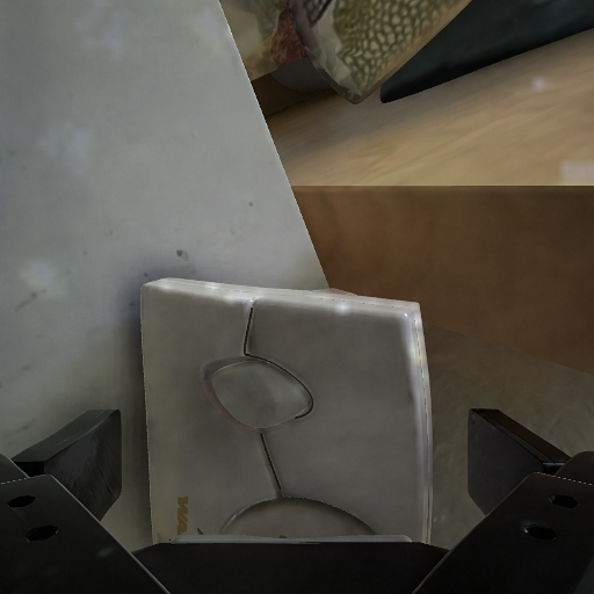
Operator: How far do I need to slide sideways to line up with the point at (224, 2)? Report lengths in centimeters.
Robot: left: 4.9 centimeters
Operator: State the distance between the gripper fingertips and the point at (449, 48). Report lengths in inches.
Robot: roughly 11.9 inches
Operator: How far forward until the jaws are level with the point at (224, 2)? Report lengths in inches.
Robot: roughly 8.7 inches
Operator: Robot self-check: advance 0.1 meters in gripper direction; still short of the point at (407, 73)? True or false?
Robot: true
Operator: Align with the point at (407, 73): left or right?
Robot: right
